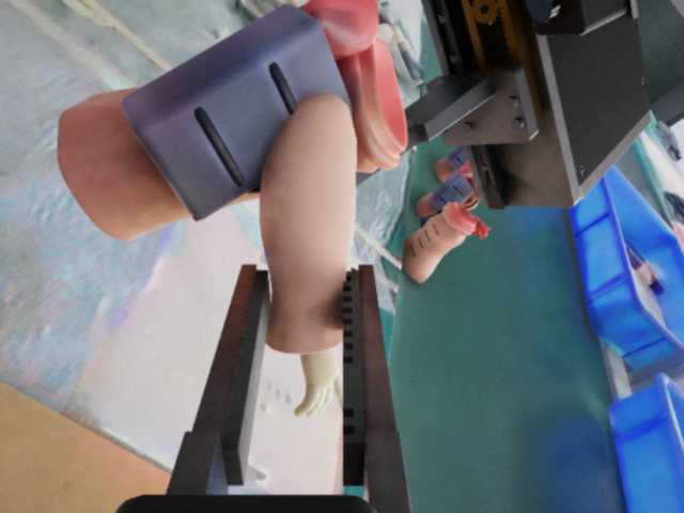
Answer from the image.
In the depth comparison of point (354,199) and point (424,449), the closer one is point (354,199).
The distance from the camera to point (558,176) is 23.7 cm.
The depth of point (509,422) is 59.6 cm.
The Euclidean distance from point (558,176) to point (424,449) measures 30.9 cm.
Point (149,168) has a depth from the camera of 14.7 cm.
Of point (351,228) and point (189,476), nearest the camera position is point (189,476).
